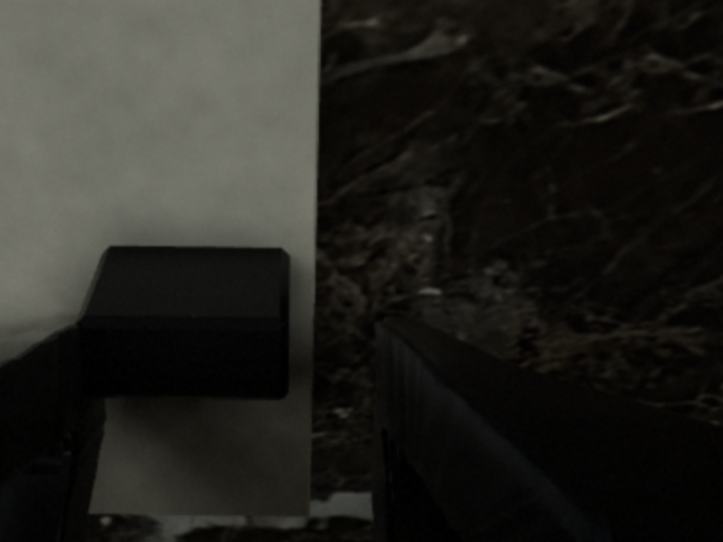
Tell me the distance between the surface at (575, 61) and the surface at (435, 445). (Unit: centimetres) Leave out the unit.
12.3
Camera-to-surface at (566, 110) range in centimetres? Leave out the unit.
18.9
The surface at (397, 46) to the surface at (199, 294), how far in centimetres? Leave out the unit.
8.6
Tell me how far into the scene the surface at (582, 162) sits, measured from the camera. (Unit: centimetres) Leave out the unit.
19.4
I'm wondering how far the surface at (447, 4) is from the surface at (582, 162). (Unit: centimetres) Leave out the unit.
3.8
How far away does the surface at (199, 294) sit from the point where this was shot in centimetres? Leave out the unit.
11.1
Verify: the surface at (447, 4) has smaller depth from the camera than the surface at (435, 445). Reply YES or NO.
NO
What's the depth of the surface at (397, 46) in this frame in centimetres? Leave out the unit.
18.3
